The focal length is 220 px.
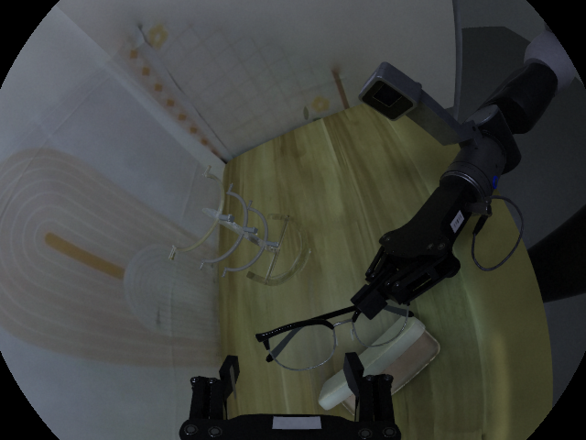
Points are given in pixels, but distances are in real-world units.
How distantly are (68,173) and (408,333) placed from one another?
0.48 metres

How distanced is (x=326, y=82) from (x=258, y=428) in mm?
539

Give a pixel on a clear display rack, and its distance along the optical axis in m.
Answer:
(267, 246), 0.378 m

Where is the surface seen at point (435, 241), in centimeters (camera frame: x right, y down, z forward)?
(10.2, 1.5, 13.6)

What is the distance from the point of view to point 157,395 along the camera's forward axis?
0.722 ft

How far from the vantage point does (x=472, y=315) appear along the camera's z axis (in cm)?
22.4

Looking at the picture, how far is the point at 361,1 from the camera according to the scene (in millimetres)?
259

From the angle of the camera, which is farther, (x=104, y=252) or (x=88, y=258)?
(x=104, y=252)

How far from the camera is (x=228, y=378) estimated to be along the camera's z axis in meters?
0.10

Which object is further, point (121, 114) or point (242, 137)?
point (242, 137)

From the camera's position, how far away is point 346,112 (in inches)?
19.27

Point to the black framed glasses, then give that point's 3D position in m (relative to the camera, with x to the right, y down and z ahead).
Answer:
[309,344], at (0.013, 0.097, 0.155)

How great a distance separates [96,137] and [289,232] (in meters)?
0.40

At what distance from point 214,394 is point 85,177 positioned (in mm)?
334

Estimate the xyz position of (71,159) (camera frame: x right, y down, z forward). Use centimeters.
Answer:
(-32.4, -8.9, 19.9)

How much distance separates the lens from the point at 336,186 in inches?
16.39

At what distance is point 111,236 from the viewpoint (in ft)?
0.81

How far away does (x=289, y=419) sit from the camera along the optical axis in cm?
6.7

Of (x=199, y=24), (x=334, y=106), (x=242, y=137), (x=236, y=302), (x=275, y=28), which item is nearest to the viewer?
(x=199, y=24)
